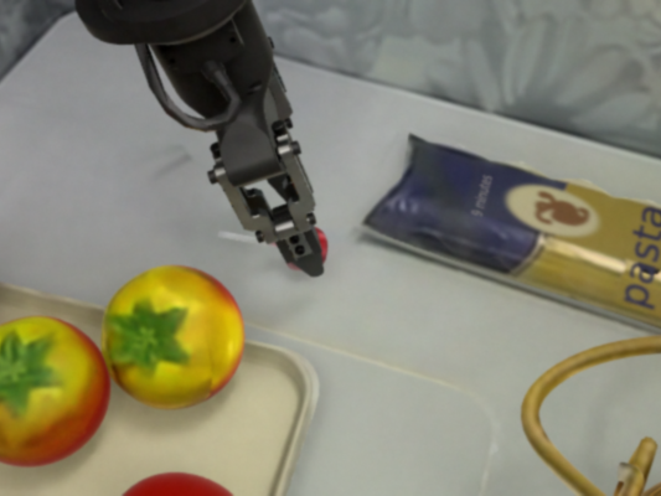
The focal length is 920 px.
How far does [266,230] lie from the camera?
0.450 meters

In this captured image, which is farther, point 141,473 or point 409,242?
point 409,242

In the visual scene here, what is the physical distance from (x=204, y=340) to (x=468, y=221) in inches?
7.22

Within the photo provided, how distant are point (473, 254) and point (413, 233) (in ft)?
0.122

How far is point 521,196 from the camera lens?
1.818 ft

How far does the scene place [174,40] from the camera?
0.370 metres

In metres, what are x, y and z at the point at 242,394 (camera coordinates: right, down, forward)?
(-0.047, 0.079, 0.494)

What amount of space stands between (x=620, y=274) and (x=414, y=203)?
126mm

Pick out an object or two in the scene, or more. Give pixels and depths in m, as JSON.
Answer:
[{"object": "brown wicker basket", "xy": [574, 366], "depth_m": 0.387}, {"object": "pasta packet", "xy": [459, 184], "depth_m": 0.561}, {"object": "red yellow tomato", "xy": [11, 403], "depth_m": 0.431}]

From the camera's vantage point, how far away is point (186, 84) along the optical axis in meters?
0.406

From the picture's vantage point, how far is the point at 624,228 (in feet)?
1.762

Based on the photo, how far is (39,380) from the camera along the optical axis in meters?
0.434

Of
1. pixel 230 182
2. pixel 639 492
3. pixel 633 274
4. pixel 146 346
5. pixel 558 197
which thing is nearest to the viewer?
pixel 639 492

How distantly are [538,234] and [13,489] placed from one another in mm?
317

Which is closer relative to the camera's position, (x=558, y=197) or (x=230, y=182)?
(x=230, y=182)

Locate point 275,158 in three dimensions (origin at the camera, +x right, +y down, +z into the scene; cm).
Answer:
(-2.5, -4.0, 41.5)

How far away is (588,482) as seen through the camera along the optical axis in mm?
343

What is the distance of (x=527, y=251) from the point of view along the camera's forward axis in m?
0.535
